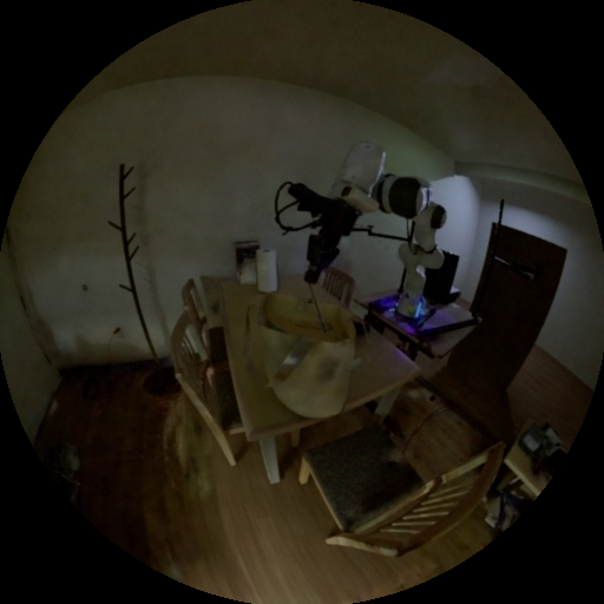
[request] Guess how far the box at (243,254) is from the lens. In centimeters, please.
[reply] About 151.5 centimeters from the camera.
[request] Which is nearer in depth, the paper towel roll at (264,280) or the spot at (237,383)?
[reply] The spot at (237,383) is closer.
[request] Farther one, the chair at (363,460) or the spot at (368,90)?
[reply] The spot at (368,90), it's more distant.
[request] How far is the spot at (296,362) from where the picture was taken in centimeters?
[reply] Approximately 41.1 centimeters.
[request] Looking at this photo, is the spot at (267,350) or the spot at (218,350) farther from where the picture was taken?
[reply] The more distant is the spot at (218,350).
